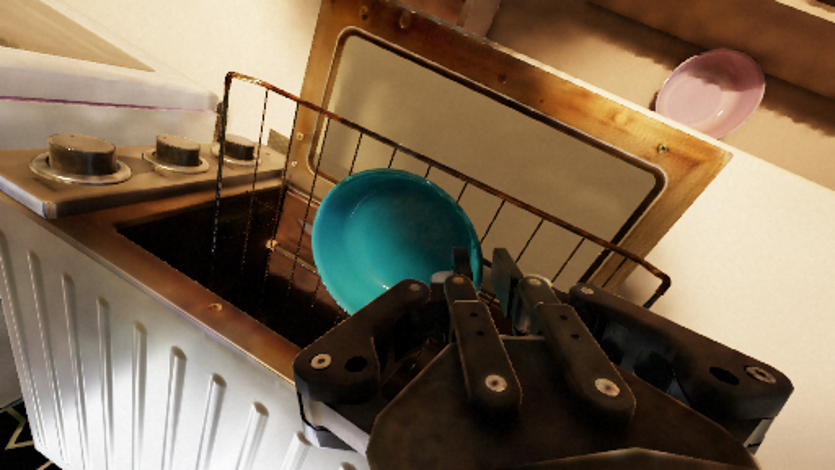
**Say how the jaws should travel, in their own frame, to arrive at point <53, 428>. I need it in inches. Return JSON. Use signs: + is right and up and forward.**
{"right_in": -13.9, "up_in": -6.9, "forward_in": 1.0}

**Sideways move to line up with point <12, 297>, please. I need it in inches. Return JSON. Use signs: + is right.**
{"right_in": -12.3}

**How far is the oven wire rack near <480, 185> from the tool's pointing line, up or down, in the wrist camera image in inches? Return JSON. Positive means up.**
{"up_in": 1.5}

**In 3D, how far are the fingertips from point <95, 426> in inches? Return JSON.**
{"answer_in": 12.7}

